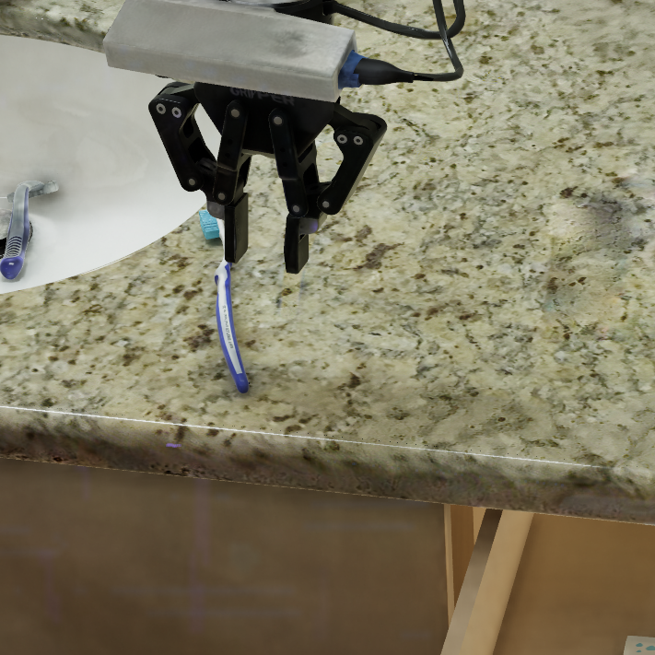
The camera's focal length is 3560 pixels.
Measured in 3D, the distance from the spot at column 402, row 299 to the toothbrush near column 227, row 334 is eleven centimetres.
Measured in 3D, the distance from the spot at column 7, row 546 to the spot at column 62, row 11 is forty-four centimetres.
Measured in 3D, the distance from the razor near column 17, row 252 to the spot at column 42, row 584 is thirty-four centimetres.
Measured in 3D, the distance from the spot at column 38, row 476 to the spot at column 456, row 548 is twenty-five centimetres.
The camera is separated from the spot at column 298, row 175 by two hundred two centimetres.
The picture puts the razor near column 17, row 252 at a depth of two hundred forty-five centimetres.
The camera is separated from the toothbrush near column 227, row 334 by two hundred ten centimetres.
